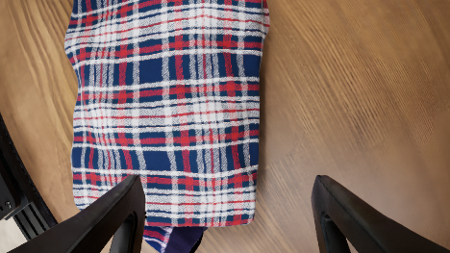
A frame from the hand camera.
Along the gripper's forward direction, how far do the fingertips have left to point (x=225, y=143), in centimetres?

About 9.5 cm.

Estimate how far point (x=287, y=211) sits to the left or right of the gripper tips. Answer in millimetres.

Right: 59 mm.

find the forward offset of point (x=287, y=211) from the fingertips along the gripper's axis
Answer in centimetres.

About 9.9 cm.

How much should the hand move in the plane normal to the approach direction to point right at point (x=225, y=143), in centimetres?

Left: 0.3 cm, down: 4.9 cm.

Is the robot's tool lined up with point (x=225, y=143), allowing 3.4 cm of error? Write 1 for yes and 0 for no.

0

